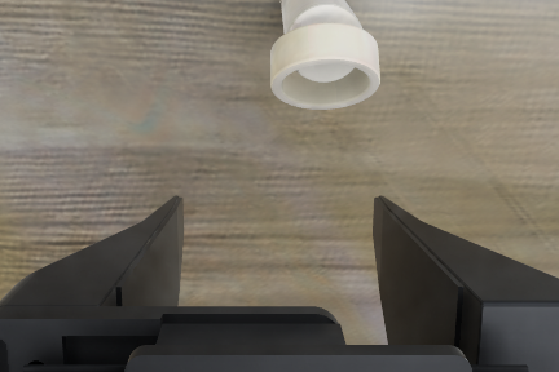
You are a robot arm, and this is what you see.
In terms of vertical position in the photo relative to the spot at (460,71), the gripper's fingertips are further down.
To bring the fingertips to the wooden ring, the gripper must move 1 cm to the right, 5 cm up and 5 cm forward.
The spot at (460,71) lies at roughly 33 cm from the camera.
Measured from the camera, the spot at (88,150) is 35 cm away.
